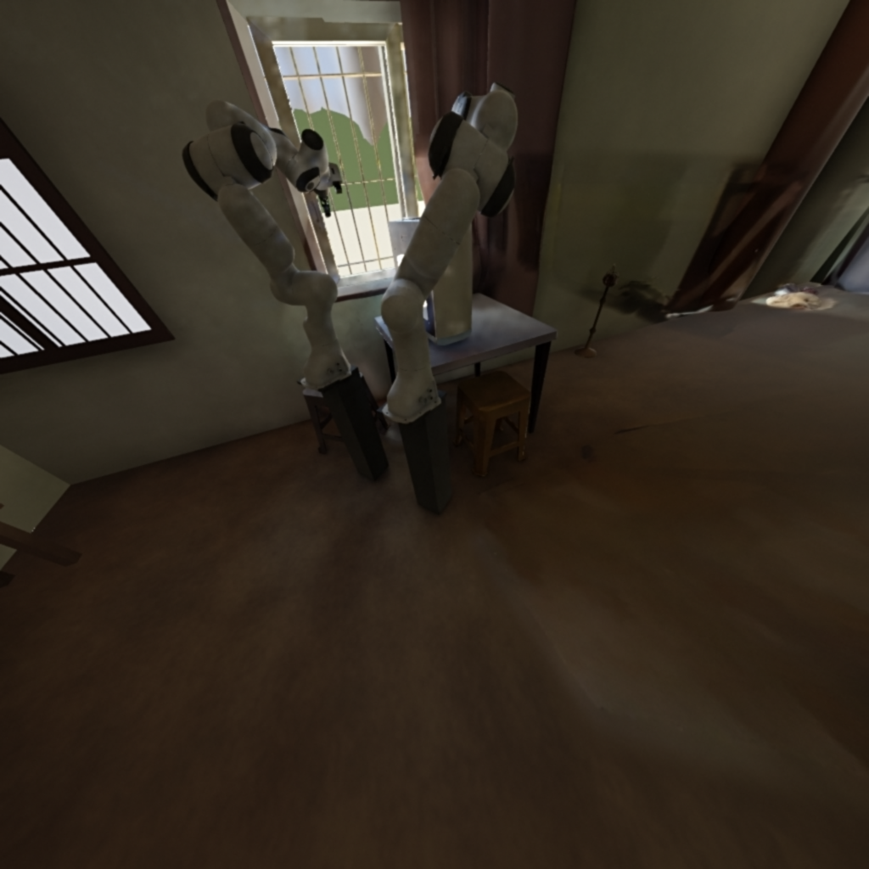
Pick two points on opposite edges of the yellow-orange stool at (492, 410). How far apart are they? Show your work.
Physical size ≈ 49.4 cm
Edges: (489, 457), (495, 370)
Apparent size = sqrt((495 - 489)^2 + (457 - 370)^2) = 87 px
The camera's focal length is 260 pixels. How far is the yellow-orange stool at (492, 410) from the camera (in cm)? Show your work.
Distance from the camera = focal length * physical size / apparent size = 260 * 49.4 / 87 = 147.6 cm
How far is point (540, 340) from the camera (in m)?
1.278
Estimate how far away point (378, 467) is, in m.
1.575
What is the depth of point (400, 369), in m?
0.862
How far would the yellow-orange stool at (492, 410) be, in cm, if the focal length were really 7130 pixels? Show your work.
Distance from the camera = focal length * physical size / apparent size = 7130 * 49.4 / 87 = 4048.5 cm
